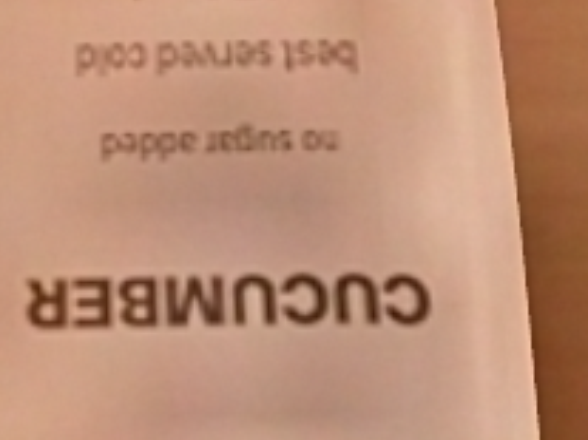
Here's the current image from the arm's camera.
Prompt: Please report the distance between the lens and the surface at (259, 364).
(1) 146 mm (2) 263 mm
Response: (1)

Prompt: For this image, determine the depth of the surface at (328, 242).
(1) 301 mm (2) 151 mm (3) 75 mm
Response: (2)

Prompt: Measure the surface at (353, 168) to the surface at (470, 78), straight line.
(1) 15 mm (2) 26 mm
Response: (1)

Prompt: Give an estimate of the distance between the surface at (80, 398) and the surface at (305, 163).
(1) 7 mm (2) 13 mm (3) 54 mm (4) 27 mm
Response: (4)

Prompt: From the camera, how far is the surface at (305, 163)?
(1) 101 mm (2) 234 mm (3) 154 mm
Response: (3)

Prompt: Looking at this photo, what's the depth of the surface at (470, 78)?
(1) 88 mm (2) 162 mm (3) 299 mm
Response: (2)

